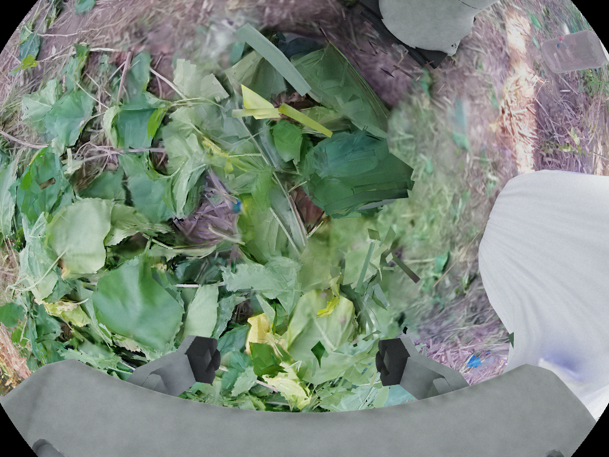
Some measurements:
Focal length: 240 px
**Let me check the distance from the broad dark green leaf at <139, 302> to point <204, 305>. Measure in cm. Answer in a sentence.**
distance from the broad dark green leaf at <139, 302> to point <204, 305> is roughly 10.2 centimetres

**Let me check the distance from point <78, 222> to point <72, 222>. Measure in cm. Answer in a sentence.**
distance from point <78, 222> to point <72, 222> is roughly 1.2 centimetres

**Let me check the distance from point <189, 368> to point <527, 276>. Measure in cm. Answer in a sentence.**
distance from point <189, 368> to point <527, 276> is roughly 39.9 centimetres

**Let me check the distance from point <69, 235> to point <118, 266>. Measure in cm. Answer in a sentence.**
distance from point <69, 235> to point <118, 266> is roughly 10.0 centimetres

